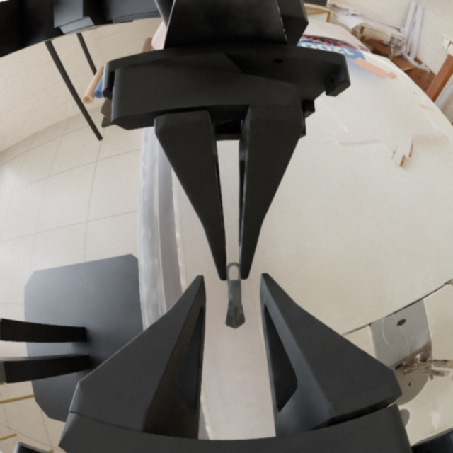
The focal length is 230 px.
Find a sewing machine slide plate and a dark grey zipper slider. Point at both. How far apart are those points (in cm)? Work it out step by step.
Sewing machine slide plate: at (395, 340), depth ≈ 12.8 cm
Dark grey zipper slider: at (234, 285), depth ≈ 11.2 cm
Difference across the image ≈ 14.3 cm
Depth difference = 12.8 − 11.2 = 1.6 cm
Total distance = √(difference across the image² + depth difference²) = √(14.3² + 1.6²) = 14.4 cm
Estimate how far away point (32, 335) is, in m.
0.357
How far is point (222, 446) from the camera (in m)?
0.026
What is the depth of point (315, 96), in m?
0.104
